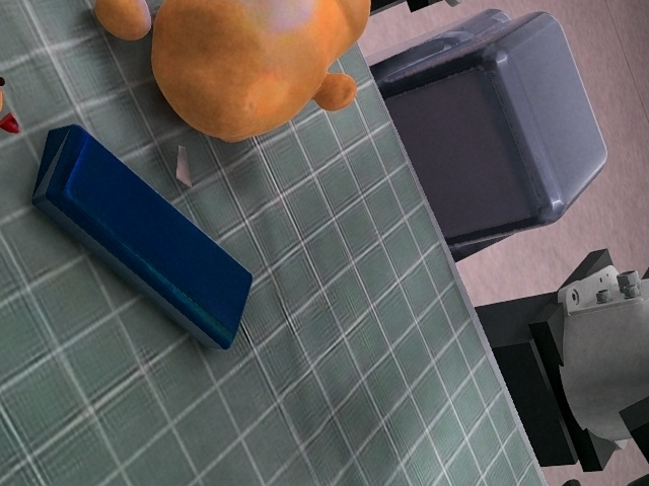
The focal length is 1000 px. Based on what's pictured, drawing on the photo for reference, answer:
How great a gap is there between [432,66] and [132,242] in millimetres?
573

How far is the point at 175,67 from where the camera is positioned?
619 millimetres

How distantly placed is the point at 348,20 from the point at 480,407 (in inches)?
15.10

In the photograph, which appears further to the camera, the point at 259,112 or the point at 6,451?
the point at 259,112

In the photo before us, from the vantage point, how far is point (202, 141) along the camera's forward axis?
68.5 centimetres

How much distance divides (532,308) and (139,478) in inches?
24.35

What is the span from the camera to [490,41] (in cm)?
104.4

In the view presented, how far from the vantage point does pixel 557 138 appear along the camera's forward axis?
1.078 m

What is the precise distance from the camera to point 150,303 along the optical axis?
24.35 inches

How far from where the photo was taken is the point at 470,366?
89.9 centimetres

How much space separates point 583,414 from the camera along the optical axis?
3.292ft

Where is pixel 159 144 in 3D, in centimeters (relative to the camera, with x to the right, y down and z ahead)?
(-10.8, -6.5, 65.3)

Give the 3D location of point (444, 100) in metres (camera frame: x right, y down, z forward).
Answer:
(0.127, -0.151, 1.060)

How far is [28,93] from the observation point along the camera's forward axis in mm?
579

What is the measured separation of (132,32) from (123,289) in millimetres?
159

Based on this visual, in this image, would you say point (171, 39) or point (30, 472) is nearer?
point (30, 472)

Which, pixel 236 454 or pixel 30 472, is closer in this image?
pixel 30 472
